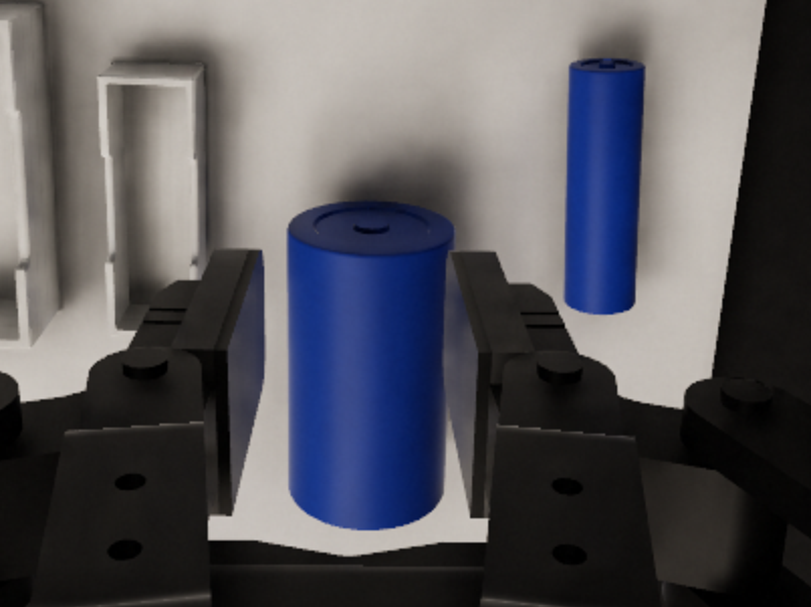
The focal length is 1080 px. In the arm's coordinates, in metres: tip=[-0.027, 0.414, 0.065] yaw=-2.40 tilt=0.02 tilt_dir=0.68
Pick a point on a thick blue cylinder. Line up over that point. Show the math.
Thick blue cylinder: pixel (339, 436)
Going straight down, the gripper lands at: (362, 184)
Gap right in the image ≈ -0.003 m
Gap up in the image ≈ -0.040 m
Image right, in the arm's axes = (cos(yaw), sin(yaw)) = (cos(-2.40), sin(-2.40)) = (-0.737, -0.675)
Image up, in the arm's axes = (-sin(yaw), cos(yaw)) = (0.675, -0.737)
Move = gap right · image right + gap up · image up = -0.003 · (-0.737, -0.675) + (-0.040) · (0.675, -0.737) = (-0.025, 0.032) m
Target = tip + move = (-0.027, 0.414) + (-0.025, 0.032) = (-0.052, 0.446) m
Length of the move = √((-0.025)² + 0.032²) = 0.041 m
Lined up to begin with (within 0.02 m)? 0.041 ≥ 0.02, so no
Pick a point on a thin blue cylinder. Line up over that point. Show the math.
Thin blue cylinder: pixel (590, 103)
Going straight down, the gripper lands at: (362, 184)
Gap right in the image ≈ 0.043 m
Gap up in the image ≈ 0.022 m
Image right, in the arm's axes = (cos(yaw), sin(yaw)) = (cos(-2.40), sin(-2.40)) = (-0.737, -0.675)
Image up, in the arm's axes = (-sin(yaw), cos(yaw)) = (0.675, -0.737)
Move = gap right · image right + gap up · image up = 0.043 · (-0.737, -0.675) + 0.022 · (0.675, -0.737) = (-0.017, -0.045) m
Target = tip + move = (-0.027, 0.414) + (-0.017, -0.045) = (-0.044, 0.369) m
Length of the move = √((-0.017)² + (-0.045)²) = 0.048 m
Lined up to begin with (within 0.02 m)? 0.048 ≥ 0.02, so no
